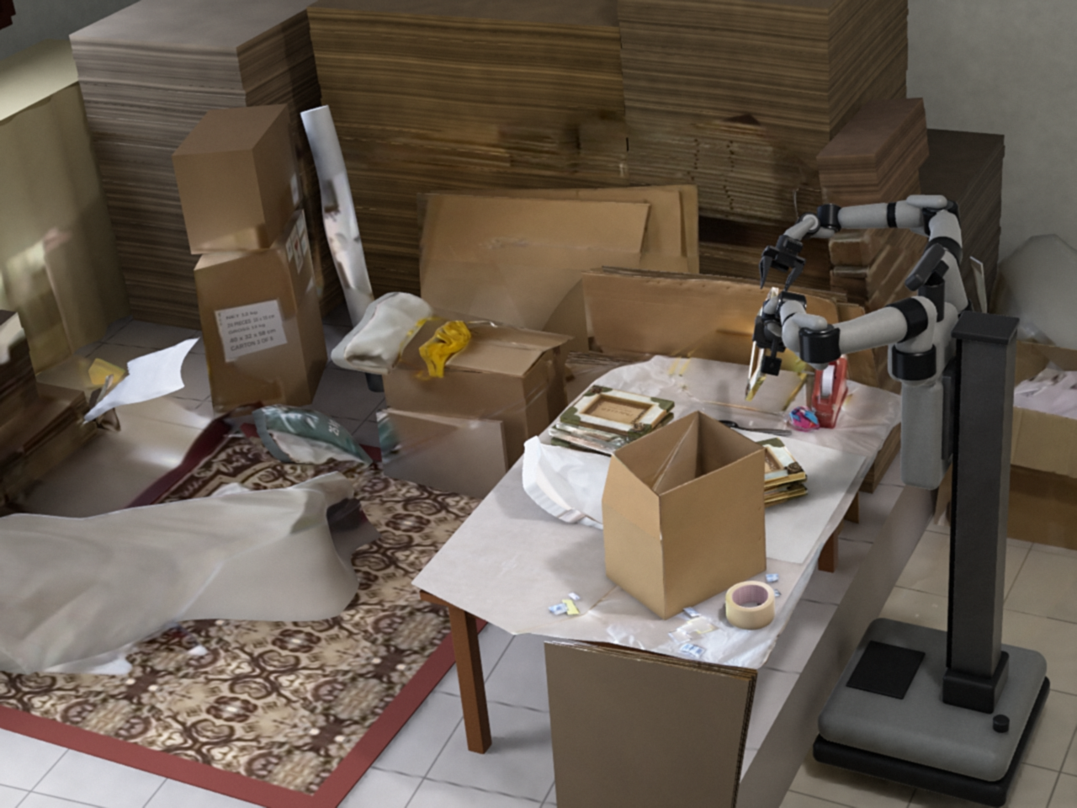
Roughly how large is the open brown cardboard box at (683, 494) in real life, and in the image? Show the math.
Real size ≈ 43.0 cm
Edges: (683, 417), (684, 610)
Size in pixels = √((684 - 683)² + (610 - 417)²) = 193 px
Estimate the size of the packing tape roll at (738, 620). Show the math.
Real size ≈ 10.3 cm
Edges: (726, 605), (774, 605)
Size in pixels = 774 - 726 = 48 px
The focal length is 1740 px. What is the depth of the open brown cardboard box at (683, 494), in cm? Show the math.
Depth = focal length · real size / size in pixels = 1740 · 43.0 / 193 = 387.7 cm
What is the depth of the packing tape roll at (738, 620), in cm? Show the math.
Depth = focal length · real size / size in pixels = 1740 · 10.3 / 48 = 373.4 cm
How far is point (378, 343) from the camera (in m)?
5.15
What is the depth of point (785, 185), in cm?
509.0
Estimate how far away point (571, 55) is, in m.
5.29
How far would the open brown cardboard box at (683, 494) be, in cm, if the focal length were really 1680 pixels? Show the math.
Depth = focal length · real size / size in pixels = 1680 · 43.0 / 193 = 374.3 cm
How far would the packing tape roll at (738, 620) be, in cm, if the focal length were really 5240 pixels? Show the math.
Depth = focal length · real size / size in pixels = 5240 · 10.3 / 48 = 1124.4 cm
